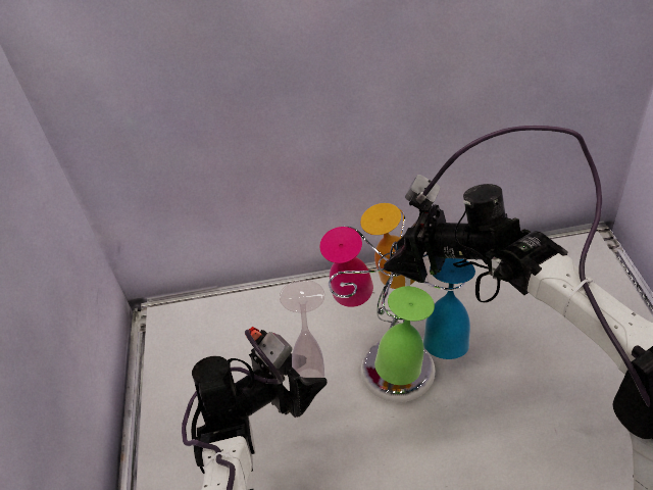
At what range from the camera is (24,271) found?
1.06 metres

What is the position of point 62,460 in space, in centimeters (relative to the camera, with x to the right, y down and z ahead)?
(-42.8, 35.0, 108.3)

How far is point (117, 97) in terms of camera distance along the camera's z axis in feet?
4.02

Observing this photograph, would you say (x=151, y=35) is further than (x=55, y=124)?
No

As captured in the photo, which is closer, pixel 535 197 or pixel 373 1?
pixel 373 1

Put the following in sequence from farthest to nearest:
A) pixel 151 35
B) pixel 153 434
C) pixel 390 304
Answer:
1. pixel 153 434
2. pixel 151 35
3. pixel 390 304

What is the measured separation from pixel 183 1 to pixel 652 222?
1.10 meters

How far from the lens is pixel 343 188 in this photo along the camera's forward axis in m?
1.46

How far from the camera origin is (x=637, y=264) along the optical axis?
159.9cm

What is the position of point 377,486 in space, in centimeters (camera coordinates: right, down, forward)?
(9.3, 44.2, 122.3)

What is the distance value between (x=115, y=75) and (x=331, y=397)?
2.451 ft

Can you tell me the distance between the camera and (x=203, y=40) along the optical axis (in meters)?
1.17

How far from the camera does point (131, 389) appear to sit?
1.47 metres

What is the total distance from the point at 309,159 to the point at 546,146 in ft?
1.72

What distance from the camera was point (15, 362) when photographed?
38.44 inches

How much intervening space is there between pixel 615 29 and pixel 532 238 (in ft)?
1.87

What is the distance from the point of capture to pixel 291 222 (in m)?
1.51
